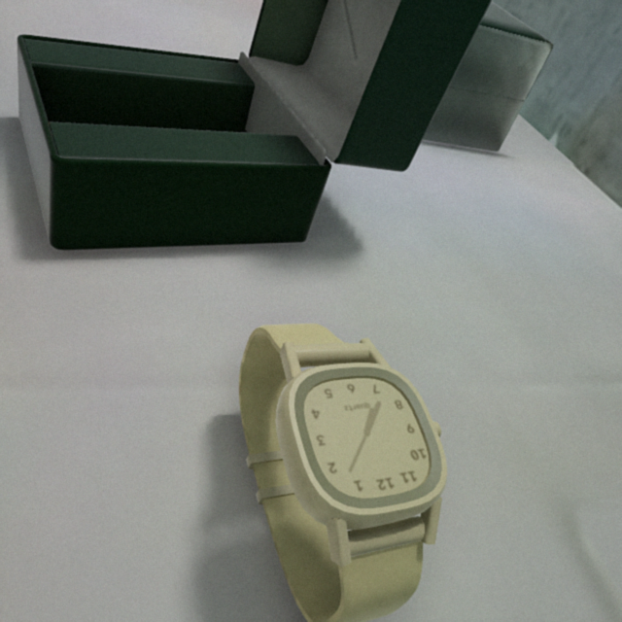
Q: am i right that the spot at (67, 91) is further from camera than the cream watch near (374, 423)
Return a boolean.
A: True
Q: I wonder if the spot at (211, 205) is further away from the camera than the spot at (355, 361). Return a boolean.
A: True
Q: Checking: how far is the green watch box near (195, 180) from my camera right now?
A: 213 millimetres.
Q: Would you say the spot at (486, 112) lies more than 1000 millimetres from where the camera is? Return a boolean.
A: False
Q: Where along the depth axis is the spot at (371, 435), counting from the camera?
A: 122 millimetres.
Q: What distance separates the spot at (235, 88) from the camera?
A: 277 millimetres.
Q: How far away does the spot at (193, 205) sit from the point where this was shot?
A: 220 millimetres.
